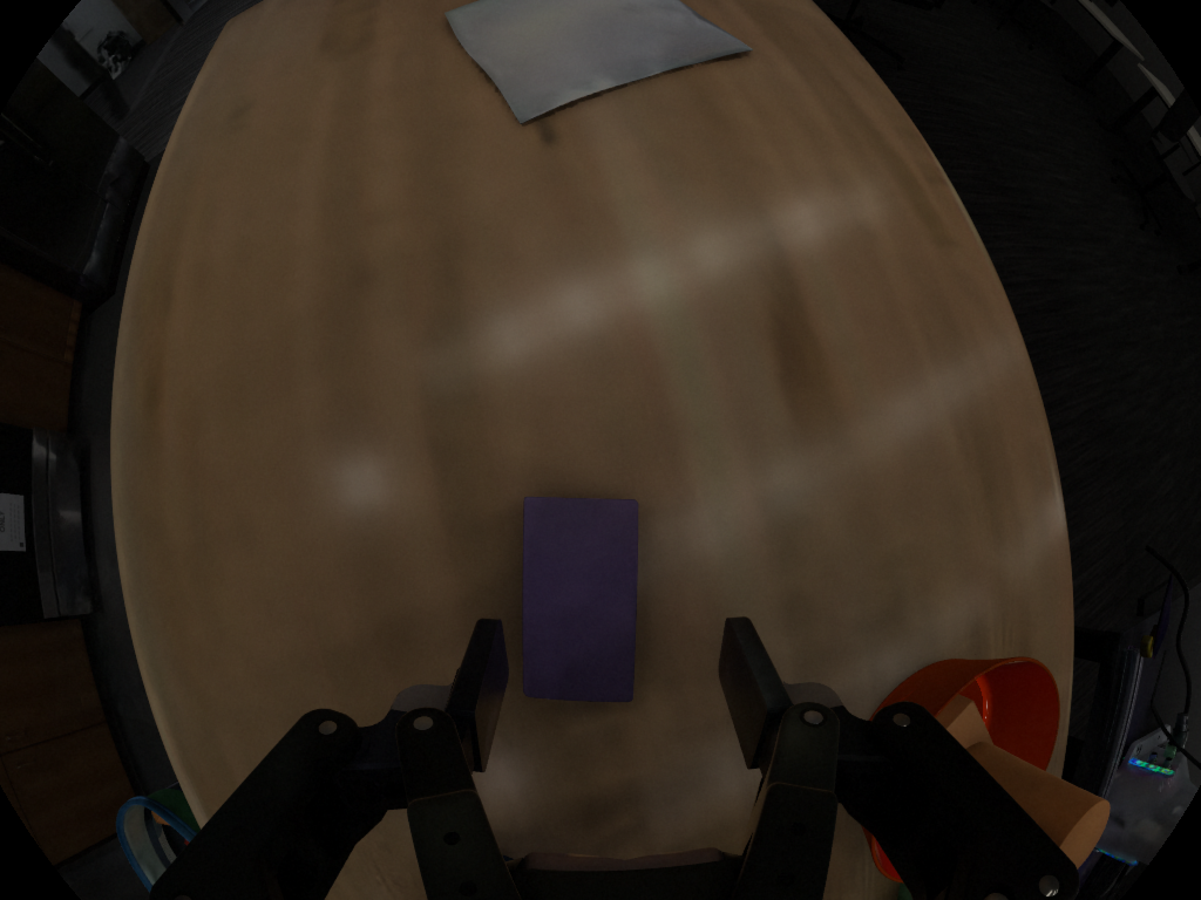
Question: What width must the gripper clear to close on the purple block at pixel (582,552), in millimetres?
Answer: 38

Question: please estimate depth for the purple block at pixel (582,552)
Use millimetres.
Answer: 154

